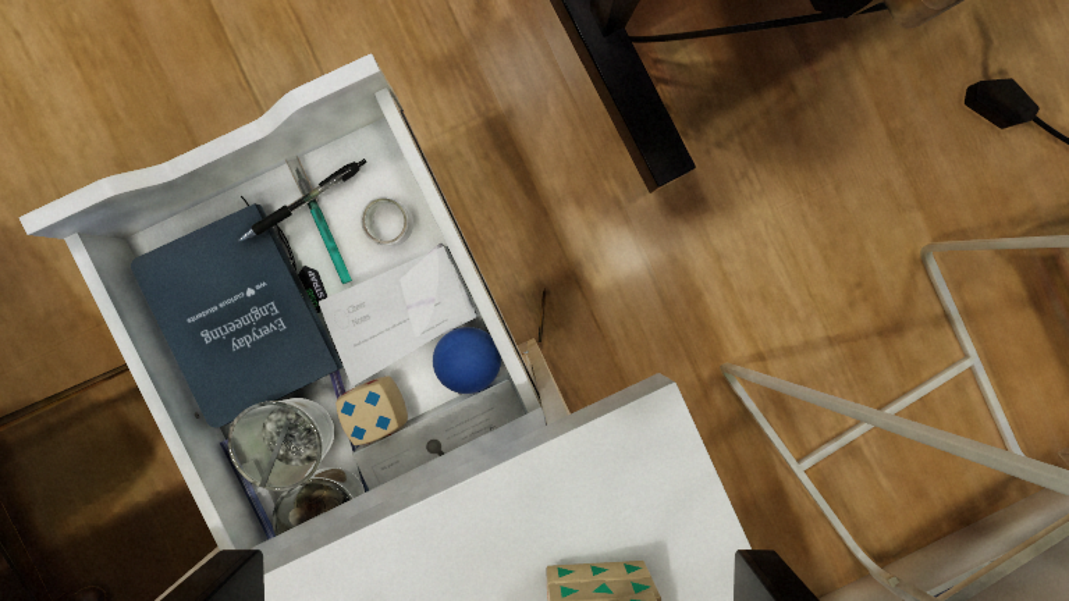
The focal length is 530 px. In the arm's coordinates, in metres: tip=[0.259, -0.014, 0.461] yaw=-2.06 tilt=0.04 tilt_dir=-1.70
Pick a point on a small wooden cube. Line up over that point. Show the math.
Small wooden cube: at (375, 422)
Where the gripper would land: (512, 351)
Gap right in the picture: about -0.128 m
Gap up in the picture: about -0.066 m
Picture right, in the arm's axes = (cos(yaw), sin(yaw)) = (cos(-2.06), sin(-2.06)) = (-0.470, -0.883)
Picture up, in the arm's axes = (-sin(yaw), cos(yaw)) = (0.883, -0.470)
Move = gap right * picture right + gap up * picture up = -0.128 * (-0.470, -0.883) + (-0.066) * (0.883, -0.470) = (0.002, 0.144) m
New position = tip + move = (0.259, -0.014) + (0.002, 0.144) = (0.261, 0.130) m
Distance to move = sqrt(0.002^2 + 0.144^2) = 0.144 m
Already lined up (within 0.02 m)? 0.144 >= 0.02, so no
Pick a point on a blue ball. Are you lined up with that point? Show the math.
Blue ball: at (473, 349)
Where the gripper would land: (512, 351)
Gap right in the picture: about -0.036 m
Gap up in the picture: about 0.001 m
Picture right, in the arm's axes = (cos(yaw), sin(yaw)) = (cos(-2.06), sin(-2.06)) = (-0.470, -0.883)
Picture up, in the arm's axes = (-sin(yaw), cos(yaw)) = (0.883, -0.470)
Move = gap right * picture right + gap up * picture up = -0.036 * (-0.470, -0.883) + 0.001 * (0.883, -0.470) = (0.018, 0.031) m
New position = tip + move = (0.259, -0.014) + (0.018, 0.031) = (0.277, 0.017) m
Distance to move = sqrt(0.018^2 + 0.031^2) = 0.036 m
Lined up (within 0.02 m)? 0.036 >= 0.02, so no
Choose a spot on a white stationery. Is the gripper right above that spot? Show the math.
White stationery: at (361, 347)
Where the gripper would land: (512, 351)
Gap right in the picture: about -0.147 m
Gap up in the picture: about 0.002 m
Picture right, in the arm's axes = (cos(yaw), sin(yaw)) = (cos(-2.06), sin(-2.06)) = (-0.470, -0.883)
Picture up, in the arm's axes = (-sin(yaw), cos(yaw)) = (0.883, -0.470)
Move = gap right * picture right + gap up * picture up = -0.147 * (-0.470, -0.883) + 0.002 * (0.883, -0.470) = (0.071, 0.129) m
New position = tip + move = (0.259, -0.014) + (0.071, 0.129) = (0.330, 0.115) m
Distance to move = sqrt(0.071^2 + 0.129^2) = 0.147 m
Lined up (within 0.02 m)? 0.147 >= 0.02, so no
